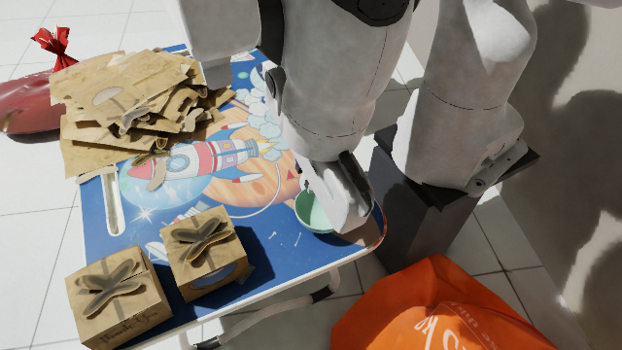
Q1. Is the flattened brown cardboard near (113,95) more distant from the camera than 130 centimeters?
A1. No

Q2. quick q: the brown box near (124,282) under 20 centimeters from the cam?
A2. No

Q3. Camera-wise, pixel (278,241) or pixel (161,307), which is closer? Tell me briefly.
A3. Pixel (161,307) is nearer.

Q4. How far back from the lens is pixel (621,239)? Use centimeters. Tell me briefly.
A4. Its depth is about 58.8 centimeters.

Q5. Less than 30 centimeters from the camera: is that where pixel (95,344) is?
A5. No

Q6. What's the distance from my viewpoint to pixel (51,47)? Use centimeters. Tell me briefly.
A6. I'd estimate 100.4 centimeters.

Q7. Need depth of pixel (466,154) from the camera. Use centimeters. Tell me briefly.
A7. About 49.3 centimeters.

